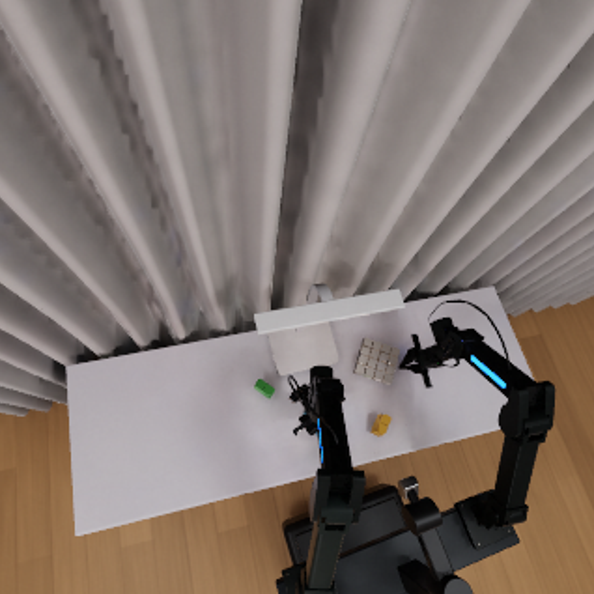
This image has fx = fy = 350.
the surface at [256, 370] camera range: 1116 millimetres.
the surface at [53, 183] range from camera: 587 millimetres.
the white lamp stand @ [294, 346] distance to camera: 1148 millimetres.
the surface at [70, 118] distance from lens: 439 millimetres.
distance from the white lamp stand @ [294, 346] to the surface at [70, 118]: 844 millimetres.
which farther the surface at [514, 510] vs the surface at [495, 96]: The surface at [514, 510].
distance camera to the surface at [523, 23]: 569 millimetres.
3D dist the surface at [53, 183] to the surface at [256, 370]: 729 millimetres.
